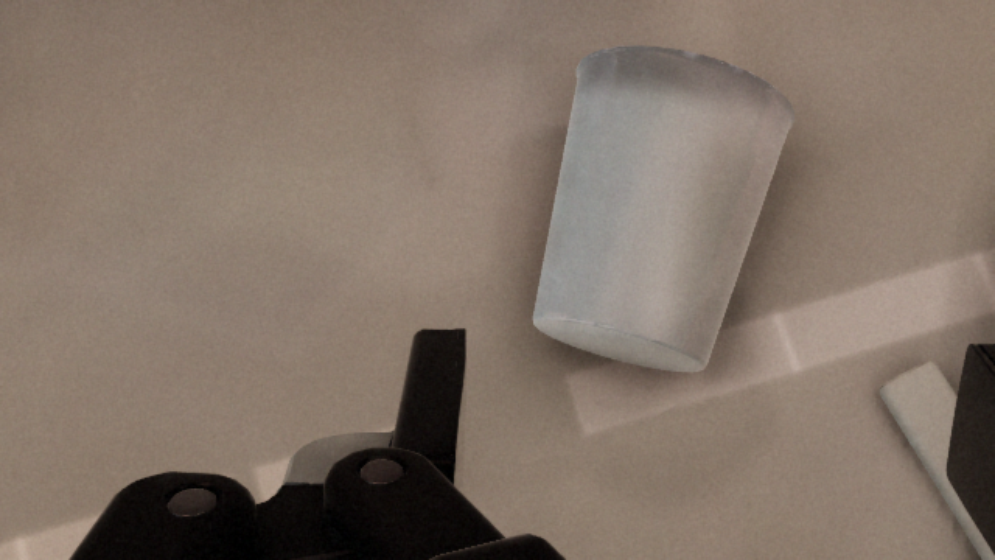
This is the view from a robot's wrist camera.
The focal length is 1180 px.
breadth of the white tapered cylinder at 622,294 ... 3.8cm
the white tapered cylinder at 622,294 maximum length ... 6.0cm
depth of the white tapered cylinder at 622,294 ... 21.0cm
